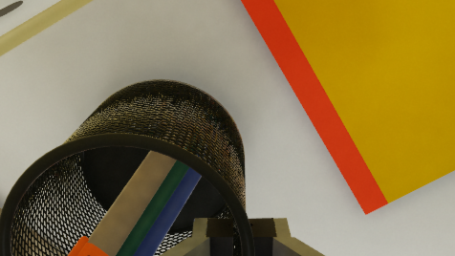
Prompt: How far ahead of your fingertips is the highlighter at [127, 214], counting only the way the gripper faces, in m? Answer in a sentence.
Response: Along the gripper's pointing direction, the highlighter at [127, 214] lies ahead of the fingertips by 0.012 meters.

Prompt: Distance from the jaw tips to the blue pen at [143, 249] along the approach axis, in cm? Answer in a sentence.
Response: For the fingertips to be even with the blue pen at [143, 249], the arm must advance 0.7 centimeters.

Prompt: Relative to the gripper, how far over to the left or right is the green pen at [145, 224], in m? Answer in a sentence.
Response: I need to move sideways to line up with the green pen at [145, 224], and the move is 0.039 meters left.

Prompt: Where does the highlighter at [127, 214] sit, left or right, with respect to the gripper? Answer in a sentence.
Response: For alignment with the highlighter at [127, 214], the direction of travel is left.

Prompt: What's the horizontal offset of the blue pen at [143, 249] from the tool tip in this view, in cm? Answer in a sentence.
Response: The side offset from the fingertips to the blue pen at [143, 249] works out to 3.9 centimeters left.

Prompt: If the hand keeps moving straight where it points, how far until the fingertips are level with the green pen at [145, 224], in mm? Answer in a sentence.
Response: The forward offset of the green pen at [145, 224] from the gripper's fingertips along the gripper's pointing direction is 15 millimeters.

